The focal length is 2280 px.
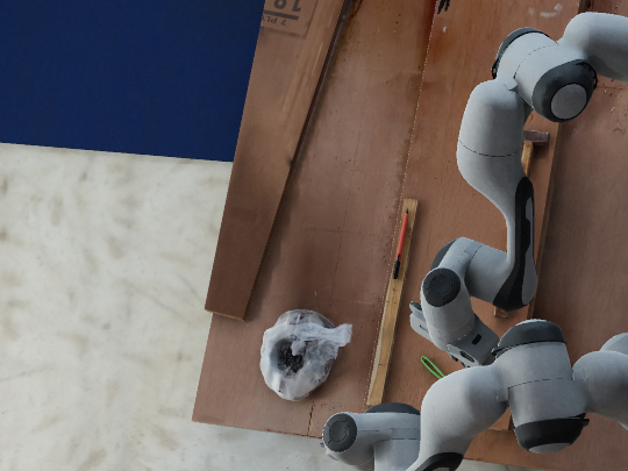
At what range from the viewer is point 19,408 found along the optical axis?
4913mm

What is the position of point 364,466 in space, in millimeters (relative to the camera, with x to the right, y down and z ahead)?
(91, 414, 4083)

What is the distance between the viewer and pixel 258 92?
4778mm

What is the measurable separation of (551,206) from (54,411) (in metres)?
1.177

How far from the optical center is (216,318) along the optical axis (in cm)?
469.5

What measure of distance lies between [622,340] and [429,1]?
3.428ft

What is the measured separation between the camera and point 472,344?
4126 mm

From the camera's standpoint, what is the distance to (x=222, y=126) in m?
4.910

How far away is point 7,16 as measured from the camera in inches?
204.12

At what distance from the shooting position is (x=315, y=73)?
4740 millimetres

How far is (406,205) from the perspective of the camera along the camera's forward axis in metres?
4.552

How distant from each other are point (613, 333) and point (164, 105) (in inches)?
46.33

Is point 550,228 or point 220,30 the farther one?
point 220,30

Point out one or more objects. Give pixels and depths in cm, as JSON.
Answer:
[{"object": "light wooden strip", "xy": [387, 349], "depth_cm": 448.4}, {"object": "brown wooden board", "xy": [304, 4], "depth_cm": 479.6}, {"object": "white plastic bag", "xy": [298, 361], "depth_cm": 456.9}]

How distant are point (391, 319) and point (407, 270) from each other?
10.6 cm

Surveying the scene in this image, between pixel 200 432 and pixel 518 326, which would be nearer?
pixel 518 326

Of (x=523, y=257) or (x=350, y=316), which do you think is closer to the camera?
(x=523, y=257)

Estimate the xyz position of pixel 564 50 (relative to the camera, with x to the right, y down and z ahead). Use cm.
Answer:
(43.1, -31.8, 392.6)
